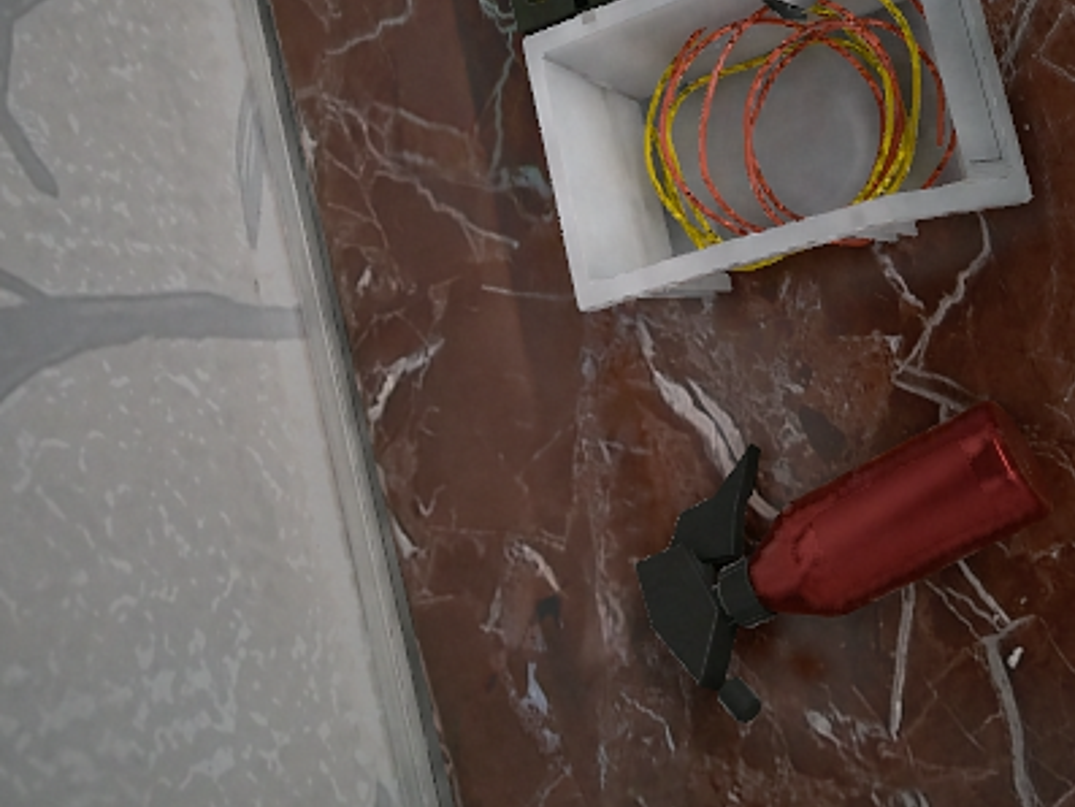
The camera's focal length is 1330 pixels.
Q: Let's figure out how wide the red bottle is. (Unit: centimeters) Reply in plain English.
A: I'd say 5.0 cm.
Q: How long is the red bottle at its longest point, in centimeters? Reply in plain English.
A: I make the red bottle about 12.5 cm.
Q: What distance is the red cable located at (743, 23) from the camera at, in centimeters? Reply in plain English.
A: 54.5 cm from the camera.
Q: I'm wondering how far the red bottle located at (903, 494) is from the red cable located at (743, 23). (Unit: centimeters) Reply in plain English.
A: Close to 20.0 cm.
